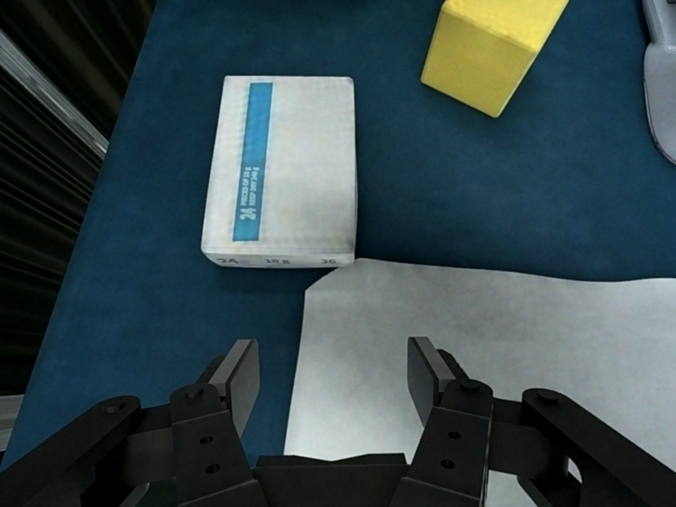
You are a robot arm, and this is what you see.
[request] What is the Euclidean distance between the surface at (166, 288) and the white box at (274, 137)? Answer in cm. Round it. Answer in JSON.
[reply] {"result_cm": 13}
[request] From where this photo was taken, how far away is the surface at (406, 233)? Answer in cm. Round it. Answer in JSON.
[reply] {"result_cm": 28}
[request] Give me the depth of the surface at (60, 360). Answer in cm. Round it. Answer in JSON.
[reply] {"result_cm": 26}
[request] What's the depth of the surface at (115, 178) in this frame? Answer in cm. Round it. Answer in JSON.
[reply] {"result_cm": 30}
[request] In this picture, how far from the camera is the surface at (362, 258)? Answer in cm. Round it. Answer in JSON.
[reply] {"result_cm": 27}
